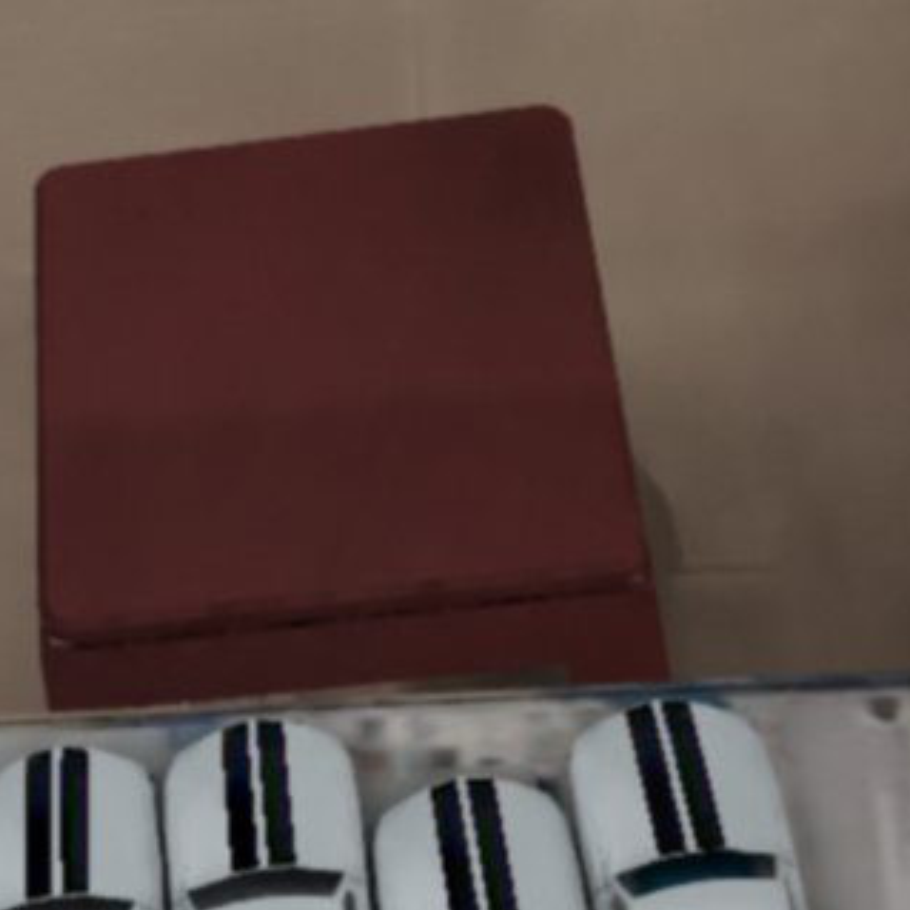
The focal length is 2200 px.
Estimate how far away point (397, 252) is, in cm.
105.6
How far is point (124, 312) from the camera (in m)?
1.060
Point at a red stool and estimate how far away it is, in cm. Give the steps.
Position in the image: (258, 309)
Opposite edges: (37, 422), (618, 393)
Size in pixels = sqrt((618 - 37)^2 + (422 - 393)^2) = 582 px
Real size ≈ 26.8 cm
Depth = focal length * real size / size in pixels = 2200 * 26.8 / 582 = 101.3 cm
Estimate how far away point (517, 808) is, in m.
0.569
